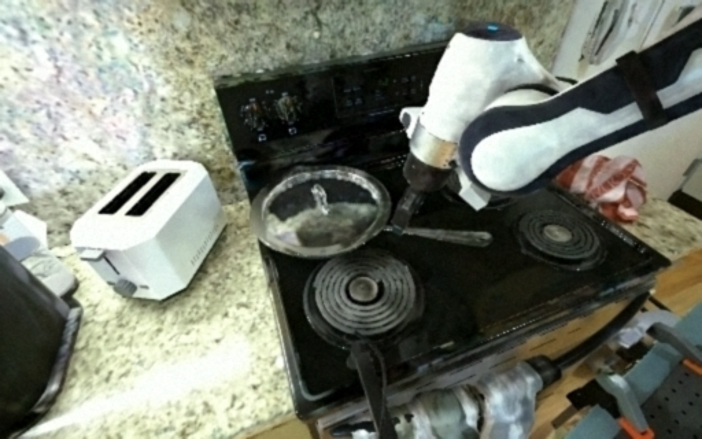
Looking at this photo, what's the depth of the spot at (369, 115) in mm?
roughly 820 mm
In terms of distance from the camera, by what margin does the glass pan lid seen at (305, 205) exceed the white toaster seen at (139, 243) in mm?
roughly 135 mm
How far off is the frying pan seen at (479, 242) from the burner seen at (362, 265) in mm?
roughly 228 mm
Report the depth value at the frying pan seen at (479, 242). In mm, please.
roughly 557 mm
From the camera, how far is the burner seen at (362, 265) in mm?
roughly 658 mm
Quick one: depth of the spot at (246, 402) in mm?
roughly 540 mm
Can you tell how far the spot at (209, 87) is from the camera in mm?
roughly 738 mm
